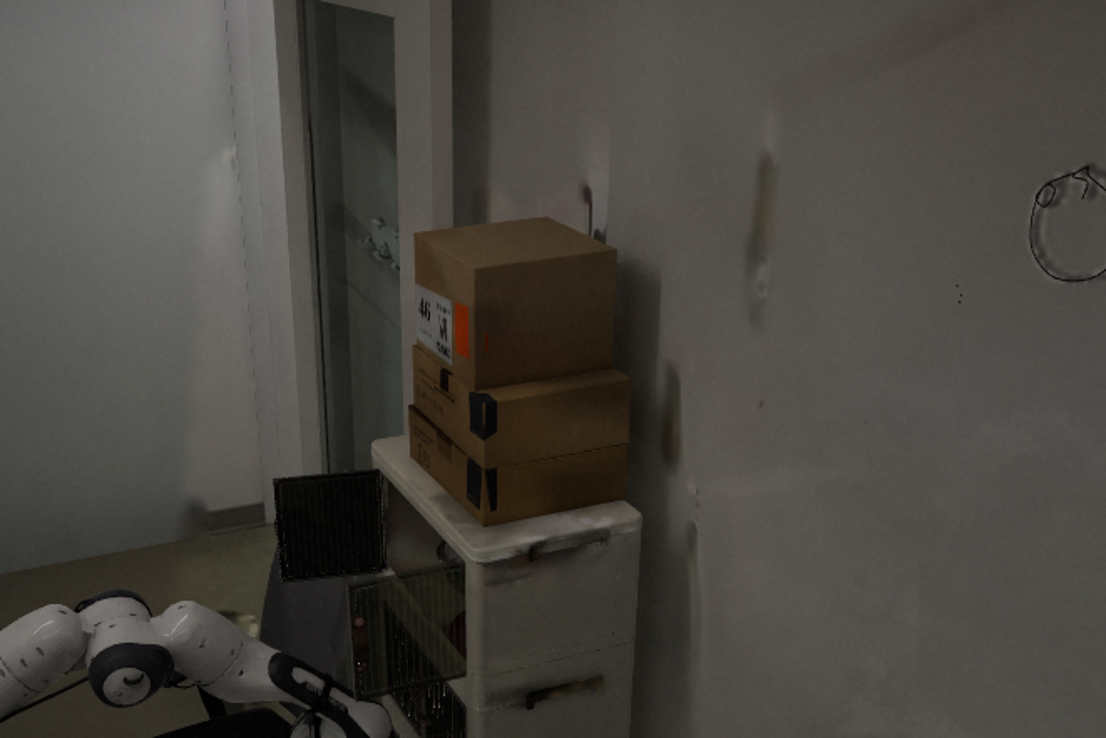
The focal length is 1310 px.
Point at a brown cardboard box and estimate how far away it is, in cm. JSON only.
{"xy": [542, 276], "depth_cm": 194.8}
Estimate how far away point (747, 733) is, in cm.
203.9
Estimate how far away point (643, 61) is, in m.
1.964
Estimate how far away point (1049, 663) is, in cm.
143.9
